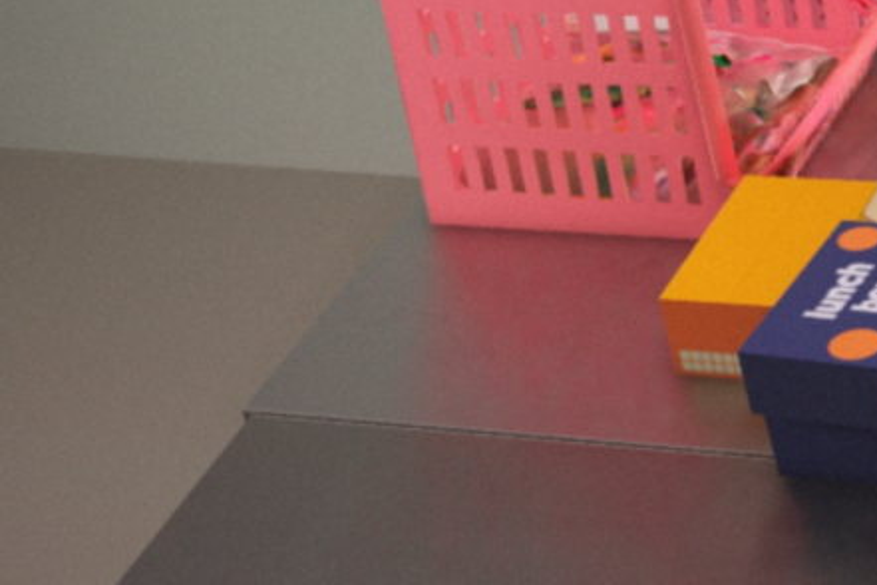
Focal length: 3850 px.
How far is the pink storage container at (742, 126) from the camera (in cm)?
305.8
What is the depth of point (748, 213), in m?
2.888
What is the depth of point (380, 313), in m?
2.998
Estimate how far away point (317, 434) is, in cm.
286.0
